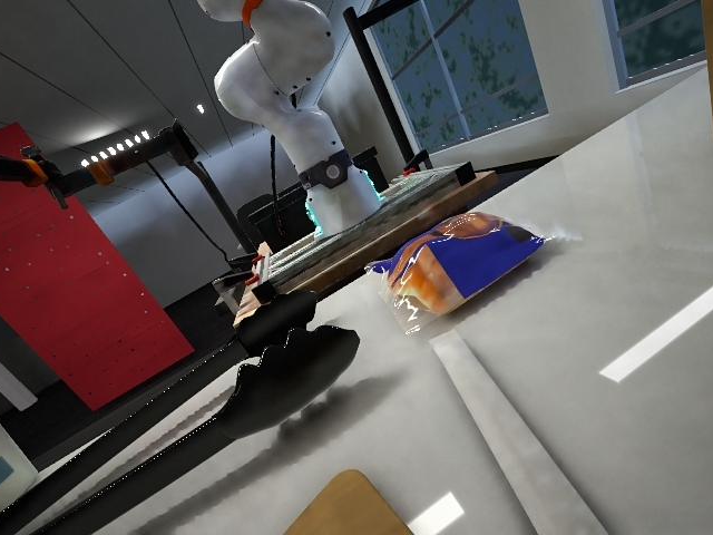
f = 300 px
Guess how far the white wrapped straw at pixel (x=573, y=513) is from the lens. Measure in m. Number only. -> 0.078
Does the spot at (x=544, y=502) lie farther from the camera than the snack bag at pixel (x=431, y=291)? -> No
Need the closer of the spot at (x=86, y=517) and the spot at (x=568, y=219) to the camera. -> spot at (x=86, y=517)
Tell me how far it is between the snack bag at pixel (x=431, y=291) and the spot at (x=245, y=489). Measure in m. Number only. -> 0.142
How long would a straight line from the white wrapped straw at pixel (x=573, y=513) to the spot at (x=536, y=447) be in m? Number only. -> 0.019
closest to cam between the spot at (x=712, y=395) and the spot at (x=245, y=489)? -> spot at (x=712, y=395)
